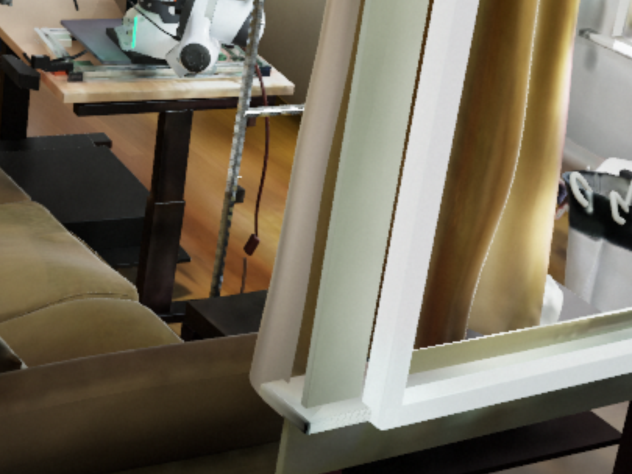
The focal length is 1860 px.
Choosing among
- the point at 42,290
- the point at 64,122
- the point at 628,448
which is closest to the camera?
the point at 42,290

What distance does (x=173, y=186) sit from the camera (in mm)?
4552

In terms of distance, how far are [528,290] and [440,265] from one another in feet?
0.752

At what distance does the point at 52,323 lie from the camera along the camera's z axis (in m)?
3.814

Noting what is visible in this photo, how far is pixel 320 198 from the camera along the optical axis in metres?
2.949

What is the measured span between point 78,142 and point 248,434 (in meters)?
2.484

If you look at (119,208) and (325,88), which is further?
(119,208)

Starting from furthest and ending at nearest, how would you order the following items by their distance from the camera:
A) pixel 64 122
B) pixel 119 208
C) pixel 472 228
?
pixel 64 122
pixel 119 208
pixel 472 228

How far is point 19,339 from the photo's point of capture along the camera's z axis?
375.5 cm

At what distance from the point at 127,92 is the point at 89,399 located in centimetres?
143.0

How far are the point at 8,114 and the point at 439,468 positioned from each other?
6.892 feet

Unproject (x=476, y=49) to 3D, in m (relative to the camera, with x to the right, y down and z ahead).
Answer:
(0.273, -0.320, 3.177)

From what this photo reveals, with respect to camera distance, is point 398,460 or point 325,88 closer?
point 325,88

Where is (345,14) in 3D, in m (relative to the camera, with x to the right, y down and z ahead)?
(0.046, -0.342, 2.870)

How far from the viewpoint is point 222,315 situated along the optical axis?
399.8 centimetres

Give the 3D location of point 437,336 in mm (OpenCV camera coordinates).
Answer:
(214, 174, 3284)

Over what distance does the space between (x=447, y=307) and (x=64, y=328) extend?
0.921 m

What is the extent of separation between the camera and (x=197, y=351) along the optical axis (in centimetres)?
323.9

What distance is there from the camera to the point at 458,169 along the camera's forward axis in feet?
10.593

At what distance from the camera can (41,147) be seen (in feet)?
18.162

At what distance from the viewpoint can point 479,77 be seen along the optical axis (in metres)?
3.165

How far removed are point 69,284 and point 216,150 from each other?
214.6 cm

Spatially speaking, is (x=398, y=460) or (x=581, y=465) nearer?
(x=398, y=460)
